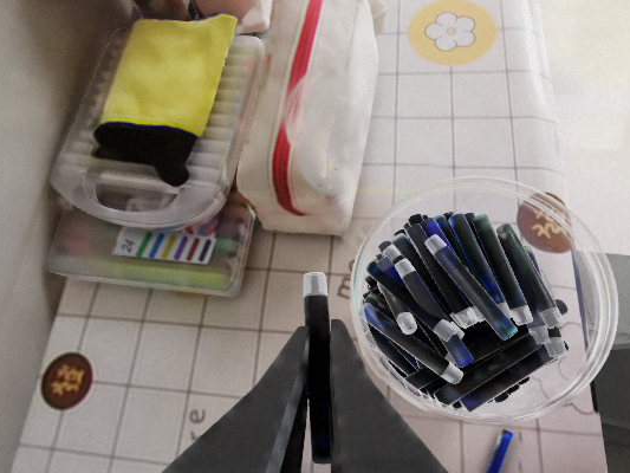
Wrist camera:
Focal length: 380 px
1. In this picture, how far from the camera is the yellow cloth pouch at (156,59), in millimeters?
305 millimeters
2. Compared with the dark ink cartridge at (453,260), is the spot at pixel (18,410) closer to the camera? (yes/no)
no
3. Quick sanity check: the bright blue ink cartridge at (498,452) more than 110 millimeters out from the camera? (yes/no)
yes
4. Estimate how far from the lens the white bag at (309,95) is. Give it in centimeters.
25.7 centimeters
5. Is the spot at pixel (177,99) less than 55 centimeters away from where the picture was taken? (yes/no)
yes
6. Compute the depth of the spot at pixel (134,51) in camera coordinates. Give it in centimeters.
31.2 centimeters
